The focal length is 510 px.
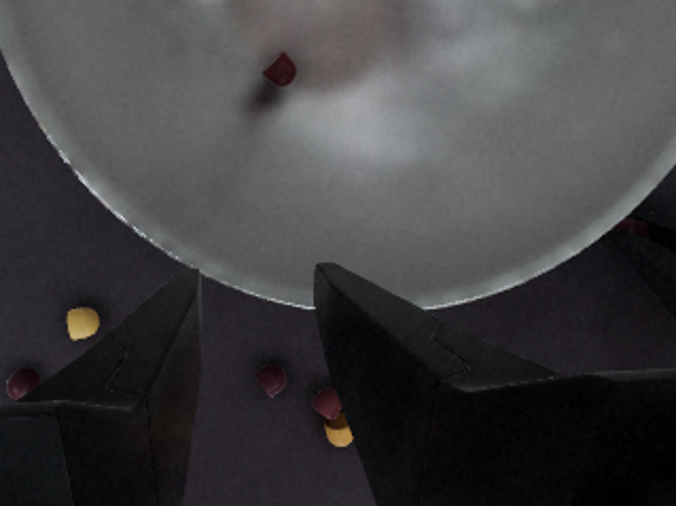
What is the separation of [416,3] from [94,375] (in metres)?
0.21

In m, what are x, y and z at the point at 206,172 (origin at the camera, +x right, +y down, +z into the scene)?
(-0.051, -0.030, 0.183)

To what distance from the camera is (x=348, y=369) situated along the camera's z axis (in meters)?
0.09

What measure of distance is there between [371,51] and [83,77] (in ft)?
0.42

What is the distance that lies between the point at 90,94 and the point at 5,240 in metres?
0.10

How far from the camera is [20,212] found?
19.9cm

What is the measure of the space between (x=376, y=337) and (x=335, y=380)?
0.078 ft

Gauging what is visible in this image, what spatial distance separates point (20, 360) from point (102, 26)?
0.15 m

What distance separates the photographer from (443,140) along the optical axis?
0.706 ft

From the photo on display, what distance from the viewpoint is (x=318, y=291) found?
10.8 cm

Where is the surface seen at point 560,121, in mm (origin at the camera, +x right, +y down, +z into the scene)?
(76, -48, 196)

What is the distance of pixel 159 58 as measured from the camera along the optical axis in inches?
7.24

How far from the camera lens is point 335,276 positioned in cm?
10.1

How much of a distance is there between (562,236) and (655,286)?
0.371 feet

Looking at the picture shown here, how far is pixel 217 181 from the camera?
0.18 m

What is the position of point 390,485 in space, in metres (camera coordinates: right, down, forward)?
(0.007, 0.035, 0.081)

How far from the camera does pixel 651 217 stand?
0.26m

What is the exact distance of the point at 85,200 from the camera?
20.6 centimetres
